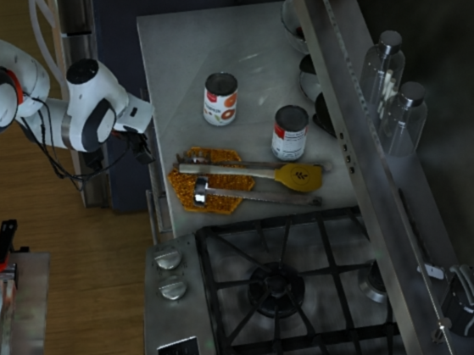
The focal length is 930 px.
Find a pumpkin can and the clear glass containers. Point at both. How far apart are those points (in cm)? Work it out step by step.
Pumpkin can: at (219, 95), depth ≈ 208.4 cm
Clear glass containers: at (381, 88), depth ≈ 113.1 cm
Difference across the image ≈ 14.9 cm
Depth difference = 208.4 - 113.1 = 95.3 cm
Distance = sqrt(difference across the image^2 + depth difference^2) = sqrt(14.9^2 + 95.3^2) = 96.5 cm
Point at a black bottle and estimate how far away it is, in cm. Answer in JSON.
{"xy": [460, 298], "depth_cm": 92.5}
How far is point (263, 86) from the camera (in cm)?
224.1
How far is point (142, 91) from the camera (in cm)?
233.5
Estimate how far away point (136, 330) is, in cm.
283.1
